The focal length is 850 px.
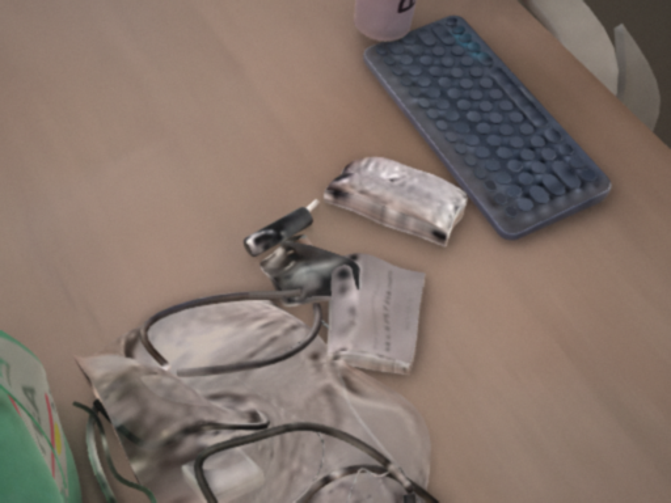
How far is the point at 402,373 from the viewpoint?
0.707m

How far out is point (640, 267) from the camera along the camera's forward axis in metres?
0.784

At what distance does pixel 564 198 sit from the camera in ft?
2.654

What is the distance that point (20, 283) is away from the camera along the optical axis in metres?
0.742

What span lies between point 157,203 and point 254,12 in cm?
28.9

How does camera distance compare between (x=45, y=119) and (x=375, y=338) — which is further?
(x=45, y=119)

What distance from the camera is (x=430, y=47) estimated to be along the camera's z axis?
92.2 centimetres

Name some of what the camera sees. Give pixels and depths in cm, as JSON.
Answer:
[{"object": "crinkled whitish packet", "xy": [399, 206], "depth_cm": 77.0}, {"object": "blue keyboard", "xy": [437, 60], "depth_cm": 91.1}, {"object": "small white packet", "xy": [371, 324], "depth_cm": 70.5}]

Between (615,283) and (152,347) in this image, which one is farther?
(615,283)

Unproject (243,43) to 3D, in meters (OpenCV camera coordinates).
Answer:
(-0.102, -0.228, 0.932)

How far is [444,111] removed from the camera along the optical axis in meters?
0.871

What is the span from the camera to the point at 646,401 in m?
0.706

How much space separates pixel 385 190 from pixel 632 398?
27.9cm

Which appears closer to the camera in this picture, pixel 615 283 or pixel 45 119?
pixel 615 283

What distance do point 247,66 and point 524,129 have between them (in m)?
0.301

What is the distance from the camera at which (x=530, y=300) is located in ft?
2.486

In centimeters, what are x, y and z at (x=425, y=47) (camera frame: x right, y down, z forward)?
(9.8, -22.2, 92.2)

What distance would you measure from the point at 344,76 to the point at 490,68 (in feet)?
0.513
